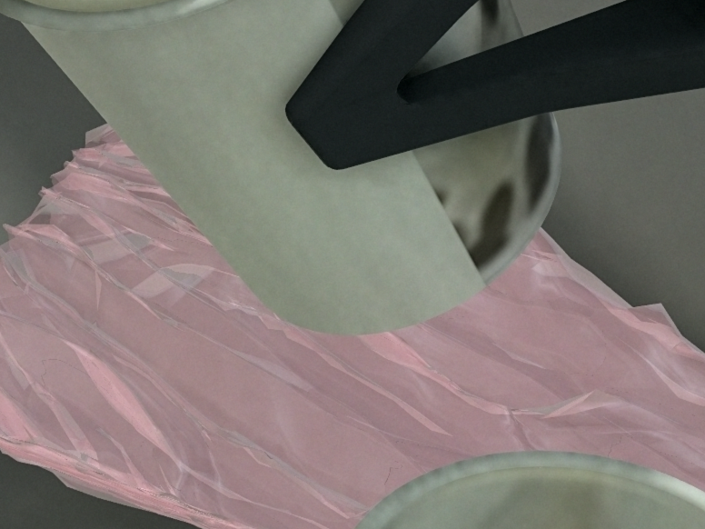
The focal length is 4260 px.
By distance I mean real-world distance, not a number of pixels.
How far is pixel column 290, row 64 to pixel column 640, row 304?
27.3 centimetres
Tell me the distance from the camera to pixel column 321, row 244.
64.8 centimetres
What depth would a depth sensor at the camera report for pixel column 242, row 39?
60.6 centimetres
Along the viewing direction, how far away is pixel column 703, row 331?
87.0 centimetres
